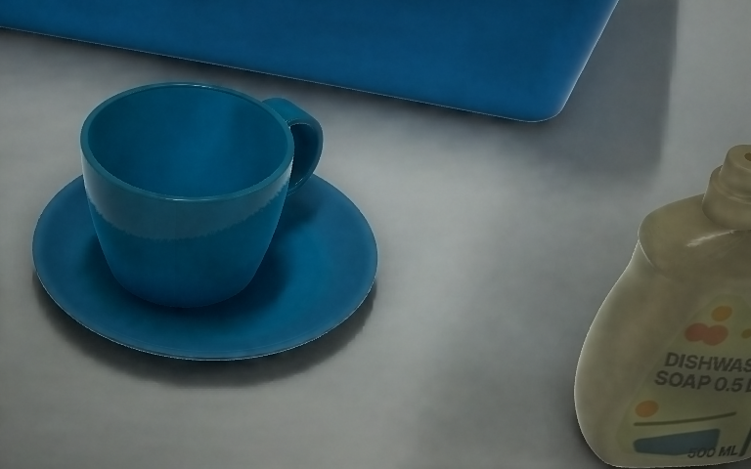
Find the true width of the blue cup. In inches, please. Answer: To fit around the blue cup, the fingers should spread 2 inches.
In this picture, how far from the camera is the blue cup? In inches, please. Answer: From the lens, the blue cup is about 19 inches away.
